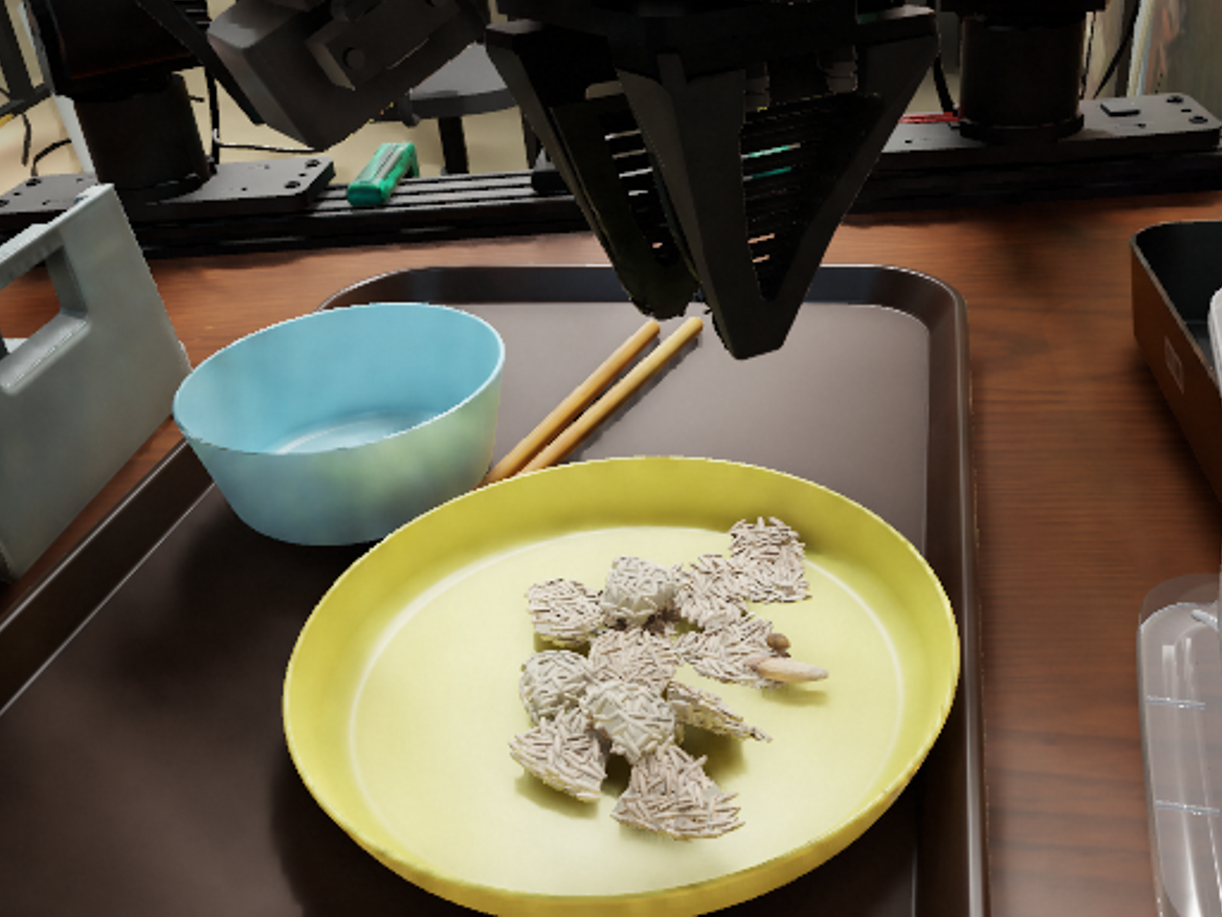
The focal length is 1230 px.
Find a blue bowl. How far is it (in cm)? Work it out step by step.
Location: (341, 468)
Edge pixels: (198, 455), (499, 395)
Size in pixels = √((499 − 198)² + (455 − 395)²) = 307 px
Physical size ≈ 10.3 cm
Distance = focal length × physical size / size in pixels = 1230 × 10.3 / 307 = 41.3 cm
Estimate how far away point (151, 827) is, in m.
0.325
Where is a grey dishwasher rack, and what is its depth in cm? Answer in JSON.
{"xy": [34, 439], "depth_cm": 45.0}
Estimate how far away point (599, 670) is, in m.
0.343
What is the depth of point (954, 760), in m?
0.302
